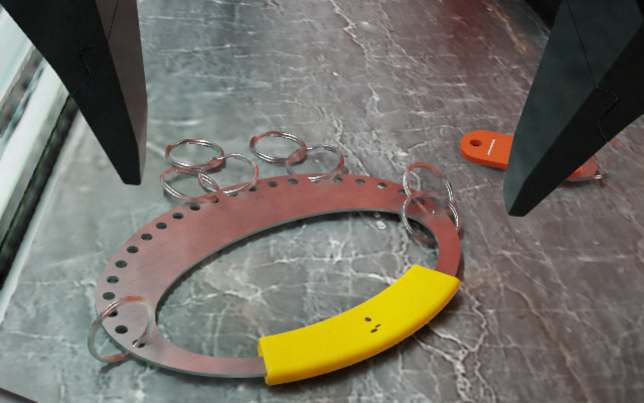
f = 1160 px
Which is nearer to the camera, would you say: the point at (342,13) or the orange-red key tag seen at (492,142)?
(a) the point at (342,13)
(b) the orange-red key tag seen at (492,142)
b

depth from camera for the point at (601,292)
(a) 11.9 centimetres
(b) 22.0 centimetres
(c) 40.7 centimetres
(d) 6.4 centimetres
c

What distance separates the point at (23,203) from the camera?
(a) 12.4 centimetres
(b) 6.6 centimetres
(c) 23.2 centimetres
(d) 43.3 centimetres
d

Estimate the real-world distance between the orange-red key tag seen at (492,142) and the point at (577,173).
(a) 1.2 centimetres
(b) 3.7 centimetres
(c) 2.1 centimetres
b

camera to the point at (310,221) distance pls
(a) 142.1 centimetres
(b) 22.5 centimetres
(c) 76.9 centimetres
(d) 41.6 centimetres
d

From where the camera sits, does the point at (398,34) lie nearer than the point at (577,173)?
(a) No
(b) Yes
a

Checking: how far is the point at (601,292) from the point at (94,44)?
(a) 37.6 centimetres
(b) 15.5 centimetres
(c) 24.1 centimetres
c

